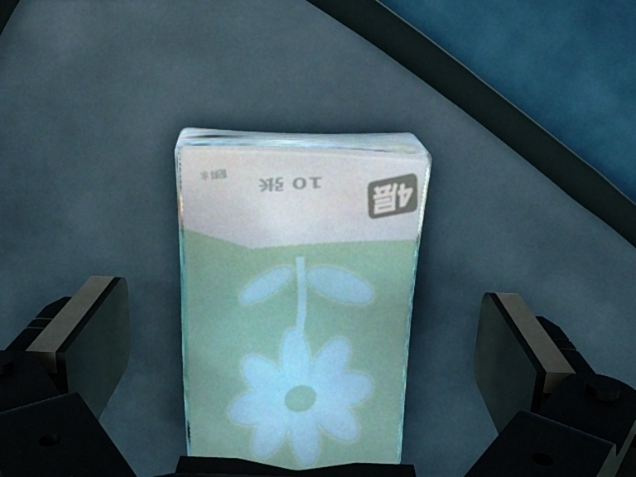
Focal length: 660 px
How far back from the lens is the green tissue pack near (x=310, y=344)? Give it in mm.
From the viewpoint of this photo, the green tissue pack near (x=310, y=344) is 150 millimetres away.
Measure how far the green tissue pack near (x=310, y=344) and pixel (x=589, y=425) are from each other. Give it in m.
The segment joining the green tissue pack near (x=310, y=344) and pixel (x=589, y=425) has a length of 0.068 metres.
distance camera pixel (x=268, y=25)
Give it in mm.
In camera coordinates, pixel (x=268, y=25) has a depth of 147 millimetres.
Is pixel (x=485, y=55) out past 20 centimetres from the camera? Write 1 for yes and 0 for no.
0
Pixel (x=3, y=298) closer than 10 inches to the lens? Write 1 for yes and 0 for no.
1
